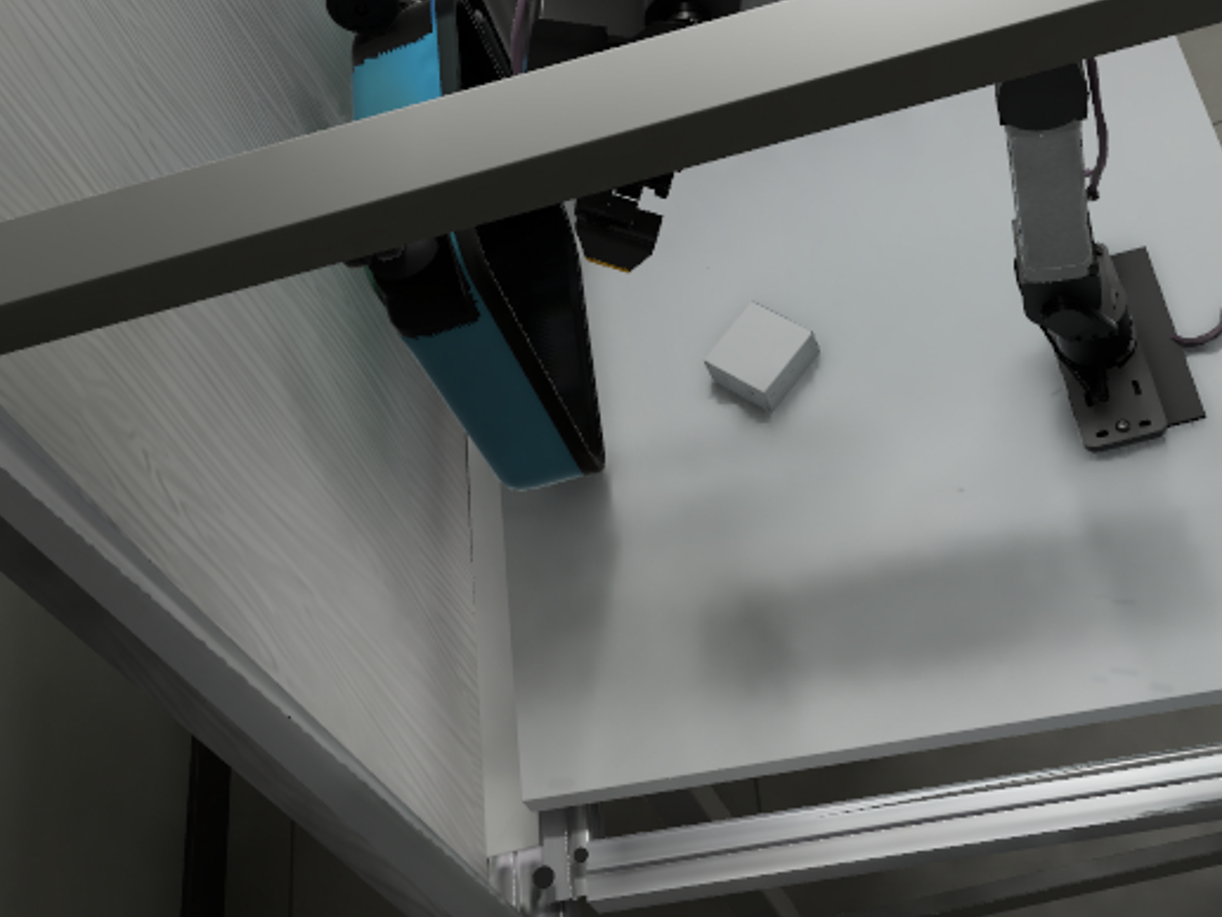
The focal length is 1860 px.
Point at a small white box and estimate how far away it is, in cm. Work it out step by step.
Position in the image: (752, 360)
Opposite edges: (733, 392), (791, 319)
Apparent size = √((791 − 733)² + (392 − 319)²) = 93 px
True size ≈ 8.3 cm
Distance = focal length × true size / apparent size = 1860 × 8.3 / 93 = 166.0 cm
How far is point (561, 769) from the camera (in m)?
1.478
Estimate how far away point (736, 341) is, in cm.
164.7
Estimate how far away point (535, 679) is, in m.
1.533
